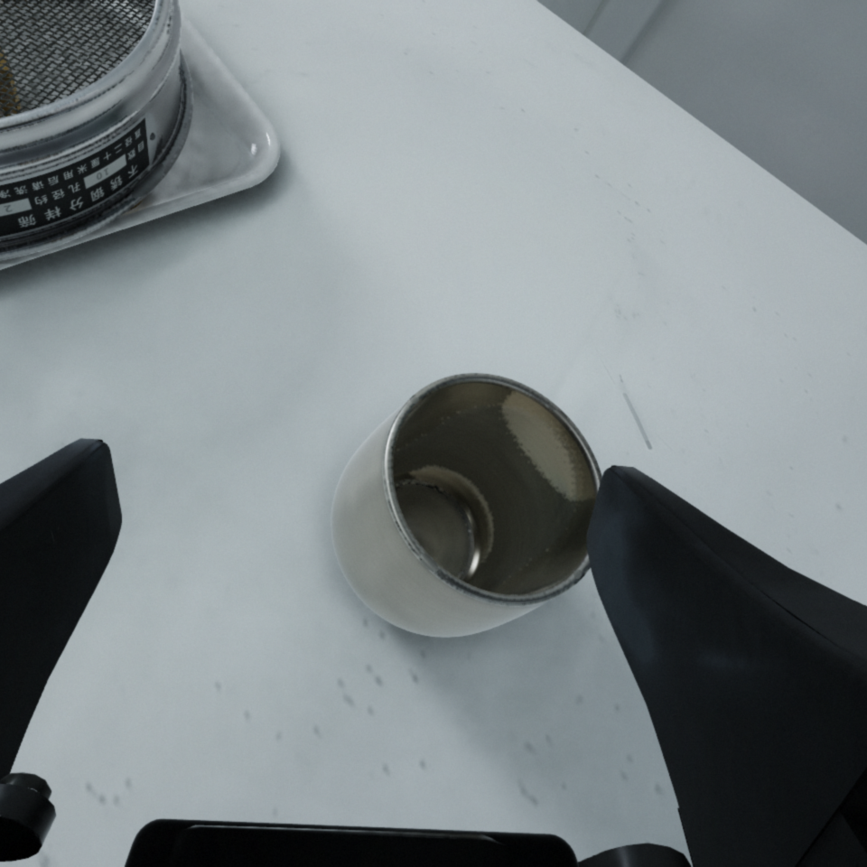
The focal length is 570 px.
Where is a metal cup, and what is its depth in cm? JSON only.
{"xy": [503, 487], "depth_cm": 21.3}
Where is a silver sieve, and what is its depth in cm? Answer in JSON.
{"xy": [46, 179], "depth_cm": 20.1}
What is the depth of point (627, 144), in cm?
37.6
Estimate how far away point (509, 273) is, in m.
0.301
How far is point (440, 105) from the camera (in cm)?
34.1
